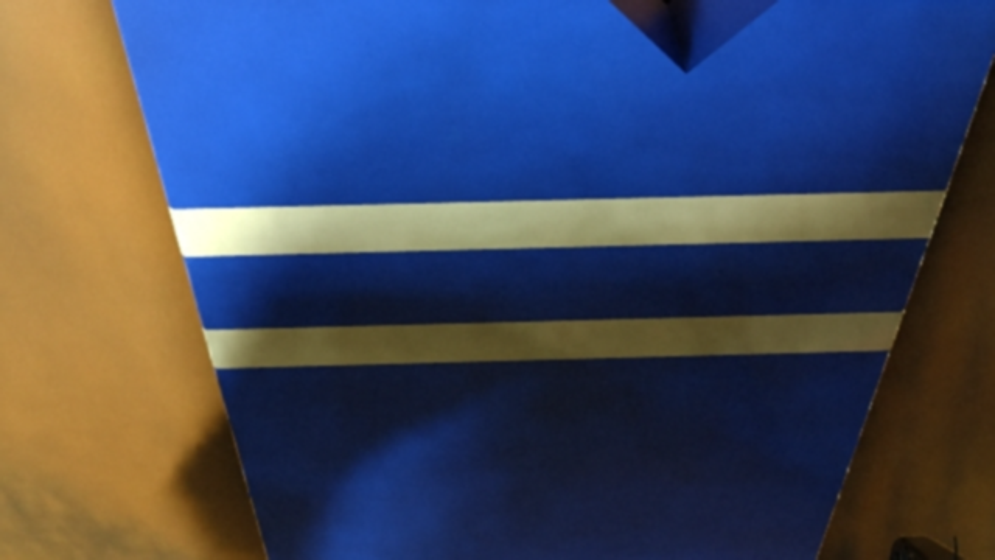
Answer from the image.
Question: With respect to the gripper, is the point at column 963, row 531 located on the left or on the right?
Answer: Right.

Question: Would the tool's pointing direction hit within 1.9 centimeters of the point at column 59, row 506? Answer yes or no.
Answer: No.

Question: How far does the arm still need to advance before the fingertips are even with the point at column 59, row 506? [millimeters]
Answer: 10 millimeters.

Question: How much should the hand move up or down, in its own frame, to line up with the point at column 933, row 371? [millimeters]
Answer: 21 millimeters up.

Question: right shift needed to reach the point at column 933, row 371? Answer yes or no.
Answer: Yes.

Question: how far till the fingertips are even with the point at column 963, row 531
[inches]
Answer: 0.5 inches.

